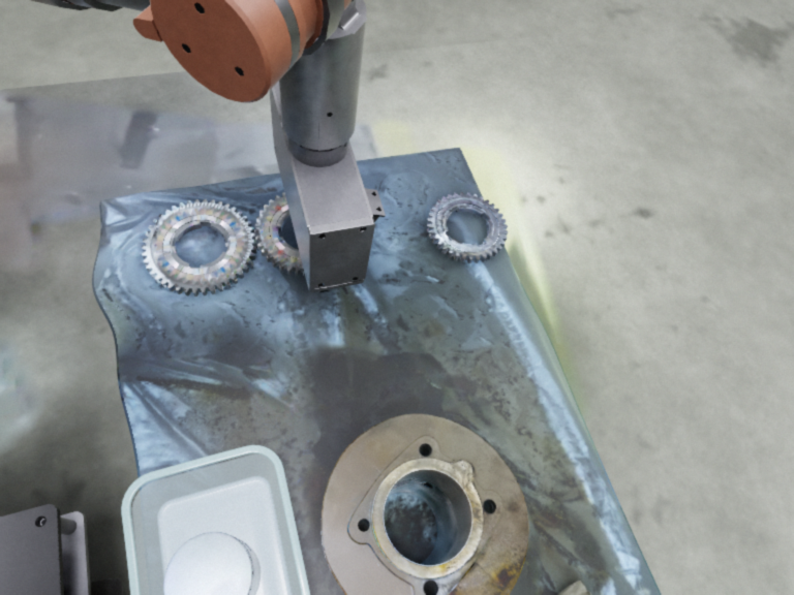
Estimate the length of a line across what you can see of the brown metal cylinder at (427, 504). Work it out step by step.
Actual size ≈ 13.3 cm
Opposite edges: (322, 504), (526, 504)
Size in pixels = 526 − 322 = 204 px
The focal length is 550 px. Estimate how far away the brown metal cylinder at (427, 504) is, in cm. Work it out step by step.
Depth = focal length × actual size / size in pixels = 550 × 13.3 / 204 = 35.9 cm
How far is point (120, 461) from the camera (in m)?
1.095
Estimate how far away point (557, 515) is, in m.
0.472
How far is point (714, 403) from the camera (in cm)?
132.1
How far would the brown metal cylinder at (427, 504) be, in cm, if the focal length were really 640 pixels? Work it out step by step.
Depth = focal length × actual size / size in pixels = 640 × 13.3 / 204 = 41.7 cm
